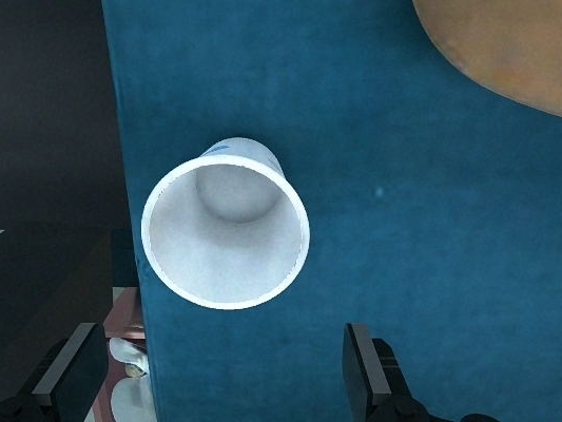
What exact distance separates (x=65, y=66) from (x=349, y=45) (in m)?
0.695

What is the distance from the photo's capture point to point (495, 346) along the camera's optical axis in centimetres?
32.0

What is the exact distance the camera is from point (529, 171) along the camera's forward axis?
275mm

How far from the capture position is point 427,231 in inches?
11.33

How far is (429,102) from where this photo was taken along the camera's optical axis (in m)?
0.259

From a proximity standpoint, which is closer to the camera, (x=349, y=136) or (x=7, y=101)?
(x=349, y=136)

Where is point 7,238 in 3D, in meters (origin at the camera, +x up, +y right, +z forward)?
(-0.039, -0.381, 0.610)

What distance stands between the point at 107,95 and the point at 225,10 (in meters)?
0.633

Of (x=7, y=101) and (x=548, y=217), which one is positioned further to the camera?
(x=7, y=101)

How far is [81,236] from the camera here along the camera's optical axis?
64.0cm

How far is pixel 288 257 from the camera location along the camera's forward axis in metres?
0.211

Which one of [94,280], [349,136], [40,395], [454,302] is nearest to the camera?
[40,395]

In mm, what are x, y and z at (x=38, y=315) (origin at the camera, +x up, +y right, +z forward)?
(-112, -260, 469)

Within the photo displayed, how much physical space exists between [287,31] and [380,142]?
0.083 m

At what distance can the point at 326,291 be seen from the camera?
303mm

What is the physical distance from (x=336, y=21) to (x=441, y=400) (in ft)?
0.908

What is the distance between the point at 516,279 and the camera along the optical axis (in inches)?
11.85

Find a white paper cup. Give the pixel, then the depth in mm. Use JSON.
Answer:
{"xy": [245, 226], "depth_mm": 273}
